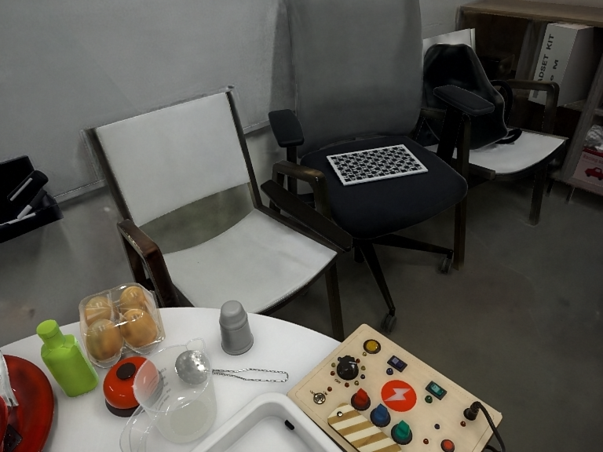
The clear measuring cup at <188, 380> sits 52 centimetres from the camera.
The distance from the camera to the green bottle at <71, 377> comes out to 52 centimetres.
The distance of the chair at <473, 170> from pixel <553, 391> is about 77 centimetres.
